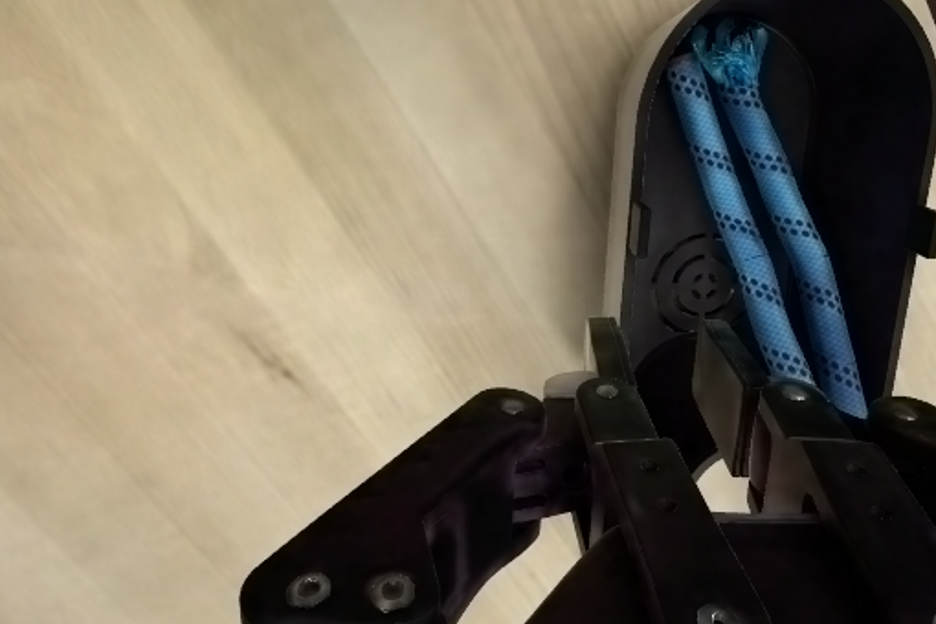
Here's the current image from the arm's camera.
Input: what's the forward distance to the blue rope at (727,204) from the fingertips along the approach axis
Measure in centimeters.
Output: About 6.4 centimetres.
Input: how far r the fingers from the spot at (384,63)
Measure in centimeters.
Output: About 13.9 centimetres.
Input: How far are the pincers' tips from the spot at (314,507)? Measure in centimeters.
Output: About 18.2 centimetres.
Input: quick check: the blue rope at (727,204) left or right of the tool tip
Output: Right.
Input: wrist camera: gripper needs up or down to point at the blue rope at (727,204)?
Output: Up.
